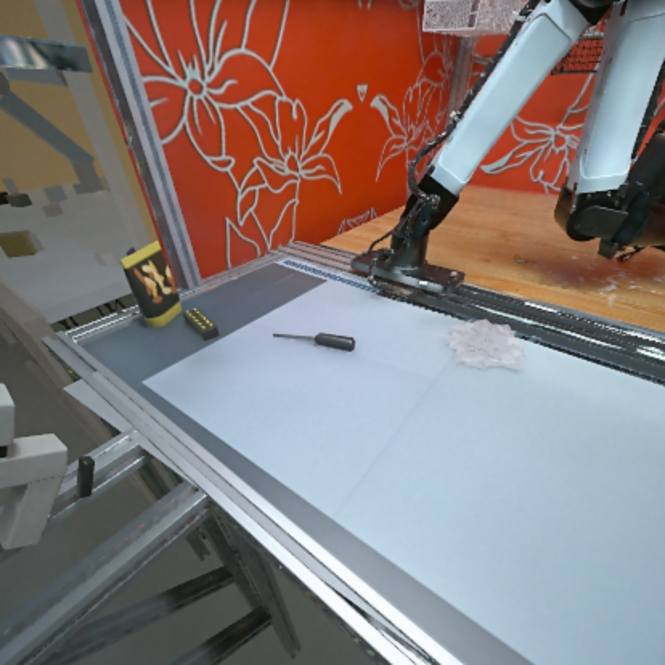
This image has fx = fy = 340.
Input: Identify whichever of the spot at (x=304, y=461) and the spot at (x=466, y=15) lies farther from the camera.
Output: the spot at (x=466, y=15)
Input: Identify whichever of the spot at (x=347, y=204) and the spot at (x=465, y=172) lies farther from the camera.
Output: the spot at (x=347, y=204)
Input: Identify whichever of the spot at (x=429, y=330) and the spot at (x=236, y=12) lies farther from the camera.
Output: the spot at (x=236, y=12)
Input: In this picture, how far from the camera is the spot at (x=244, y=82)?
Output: roughly 26.7 inches
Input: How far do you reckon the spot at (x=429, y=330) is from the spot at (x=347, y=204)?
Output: roughly 22.8 inches
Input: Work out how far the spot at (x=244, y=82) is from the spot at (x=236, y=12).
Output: roughly 3.1 inches
